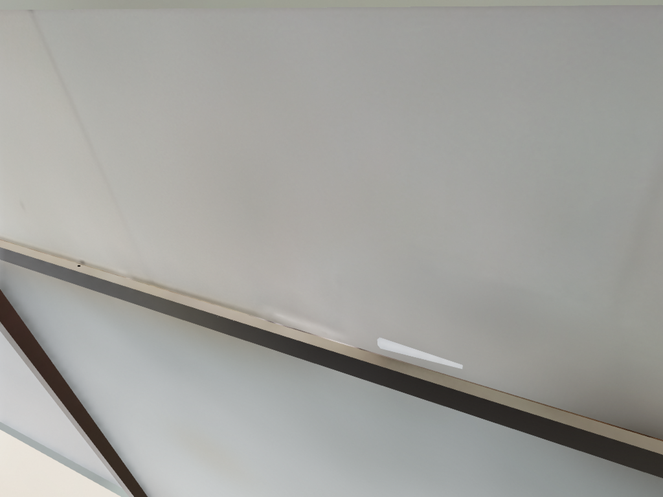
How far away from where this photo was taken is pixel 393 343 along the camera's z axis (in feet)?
1.262

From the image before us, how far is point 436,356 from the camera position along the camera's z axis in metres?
0.371

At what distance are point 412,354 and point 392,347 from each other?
0.056 ft

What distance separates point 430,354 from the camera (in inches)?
14.70

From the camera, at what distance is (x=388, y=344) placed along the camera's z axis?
0.387 m

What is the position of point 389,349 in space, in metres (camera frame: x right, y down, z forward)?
(0.046, 0.080, 0.391)

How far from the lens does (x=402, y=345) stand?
0.382 metres

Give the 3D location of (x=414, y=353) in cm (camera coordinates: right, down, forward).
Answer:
(6.4, 8.1, 38.0)

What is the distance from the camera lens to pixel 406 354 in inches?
15.21

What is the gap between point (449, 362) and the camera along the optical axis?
0.369 meters

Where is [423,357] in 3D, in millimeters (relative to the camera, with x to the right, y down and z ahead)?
(70, 83, 378)

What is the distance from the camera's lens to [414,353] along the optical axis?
379mm

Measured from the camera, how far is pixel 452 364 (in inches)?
14.51
